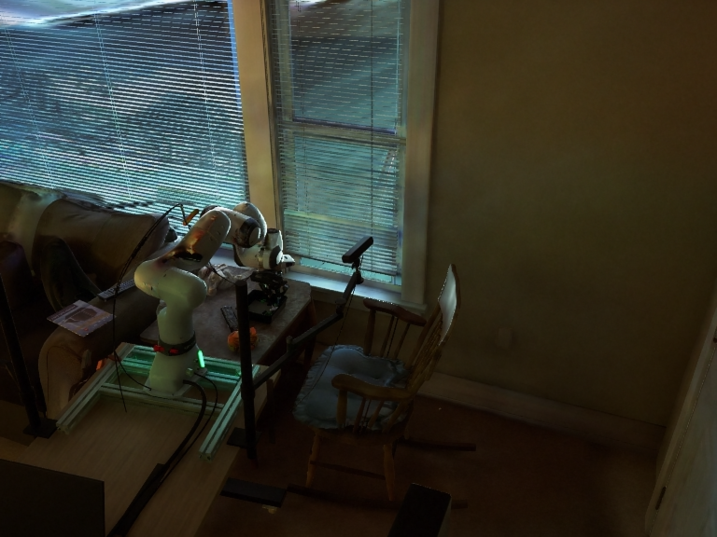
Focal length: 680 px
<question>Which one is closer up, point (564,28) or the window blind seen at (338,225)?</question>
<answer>Point (564,28)</answer>
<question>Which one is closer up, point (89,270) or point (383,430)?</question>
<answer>Point (383,430)</answer>
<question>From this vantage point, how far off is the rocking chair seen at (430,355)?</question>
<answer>About 2.46 m</answer>
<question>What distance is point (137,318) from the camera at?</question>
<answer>About 2.79 m</answer>
